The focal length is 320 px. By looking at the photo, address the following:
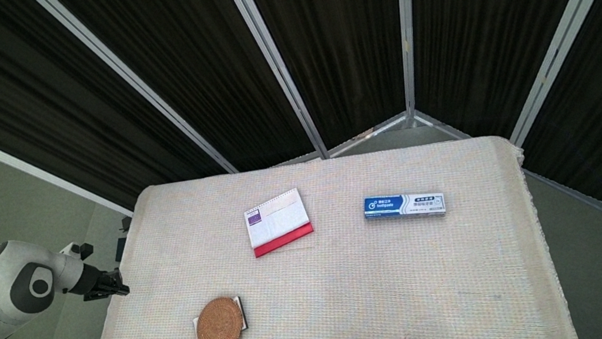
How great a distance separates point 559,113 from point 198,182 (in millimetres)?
1396

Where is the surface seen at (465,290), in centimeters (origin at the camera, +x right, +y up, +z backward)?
(43.1, -31.5, -84.0)

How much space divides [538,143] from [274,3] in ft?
4.045

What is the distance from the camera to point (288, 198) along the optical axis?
111.6 centimetres

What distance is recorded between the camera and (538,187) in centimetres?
154.3

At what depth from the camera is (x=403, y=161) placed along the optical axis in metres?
1.055

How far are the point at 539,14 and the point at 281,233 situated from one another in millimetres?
1039

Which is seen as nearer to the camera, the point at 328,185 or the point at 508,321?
the point at 508,321

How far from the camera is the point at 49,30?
0.996m

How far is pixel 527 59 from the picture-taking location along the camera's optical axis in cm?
111.0

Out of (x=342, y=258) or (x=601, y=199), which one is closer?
(x=342, y=258)

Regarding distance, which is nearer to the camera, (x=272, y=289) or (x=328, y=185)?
(x=272, y=289)

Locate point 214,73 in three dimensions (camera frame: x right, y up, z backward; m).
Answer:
(-0.348, 0.383, -1.291)

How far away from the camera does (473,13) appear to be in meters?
1.119

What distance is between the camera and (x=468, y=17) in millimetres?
1142

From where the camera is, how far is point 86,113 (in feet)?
3.997

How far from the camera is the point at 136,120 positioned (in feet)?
4.444

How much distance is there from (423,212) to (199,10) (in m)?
0.959

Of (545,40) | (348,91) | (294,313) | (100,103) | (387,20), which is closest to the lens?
(294,313)

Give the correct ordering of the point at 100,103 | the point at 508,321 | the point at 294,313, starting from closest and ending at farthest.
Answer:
the point at 508,321, the point at 294,313, the point at 100,103

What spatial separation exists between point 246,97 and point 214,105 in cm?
14.3

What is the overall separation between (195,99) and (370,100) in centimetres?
87.7

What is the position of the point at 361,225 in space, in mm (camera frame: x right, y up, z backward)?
(190, -173, -1005)
